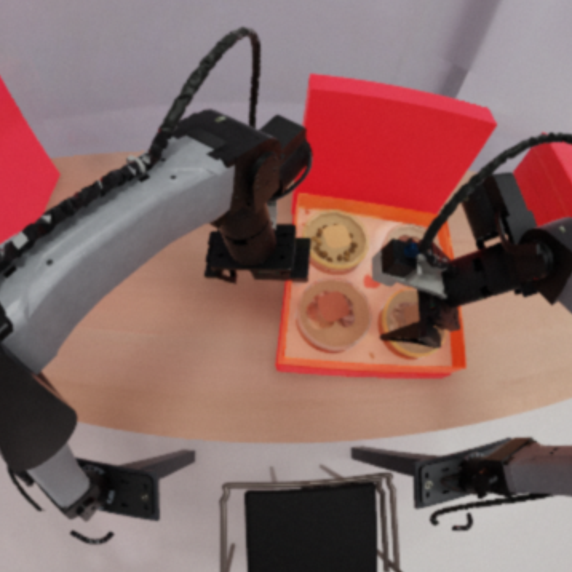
**Question:** Out of the surface at x=158, y=136 and the chair near x=323, y=547, which is closer in? Use a full sentence.
**Answer:** In the depth comparison of the surface at x=158, y=136 and the chair near x=323, y=547, the closer one is the surface at x=158, y=136.

**Question:** For this image, determine the depth of the round container near x=337, y=313. Use a full sentence.
**Answer:** From the viewpoint of this photo, the round container near x=337, y=313 is 0.486 m away.

**Question:** Give me the range from the camera to the surface at x=182, y=157. Use a full sentence.
**Answer:** The camera sees the surface at x=182, y=157 at a depth of 0.202 m.

**Question:** distance from the surface at x=400, y=462 to the round container near x=337, y=313? Use a full sentence.
**Answer:** Taking depth into account, the surface at x=400, y=462 and the round container near x=337, y=313 are 0.492 m apart.

**Question:** Work out whether the surface at x=24, y=170 or the surface at x=400, y=462 is the more distant one. Use a full sentence.
**Answer:** Depth comparison of the surface at x=24, y=170 and the surface at x=400, y=462: the farther is the surface at x=400, y=462.

**Question:** Which lies at the greater depth: the surface at x=360, y=542 or the surface at x=542, y=242? Use a full sentence.
**Answer:** Checking the surface at x=360, y=542 against the surface at x=542, y=242, the farther from the camera turns out to be the surface at x=360, y=542.

